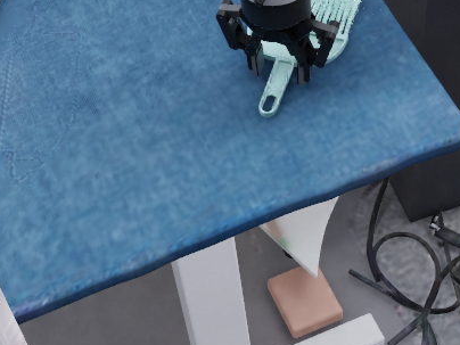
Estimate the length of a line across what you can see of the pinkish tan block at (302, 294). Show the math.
Real size ≈ 10.8 cm
Edge pixels: (290, 270), (319, 328)
Size in the image = √((319 − 290)² + (328 − 270)²) = 65 px
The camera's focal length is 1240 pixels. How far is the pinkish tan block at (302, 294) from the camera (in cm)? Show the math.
Distance from the camera = focal length × real size ÷ size in the image = 1240 × 10.8 ÷ 65 = 206.0 cm
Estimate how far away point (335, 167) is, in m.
1.366
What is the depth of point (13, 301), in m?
1.319
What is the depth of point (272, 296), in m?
2.067
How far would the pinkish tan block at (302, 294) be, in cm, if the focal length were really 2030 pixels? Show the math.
Distance from the camera = focal length × real size ÷ size in the image = 2030 × 10.8 ÷ 65 = 337.3 cm
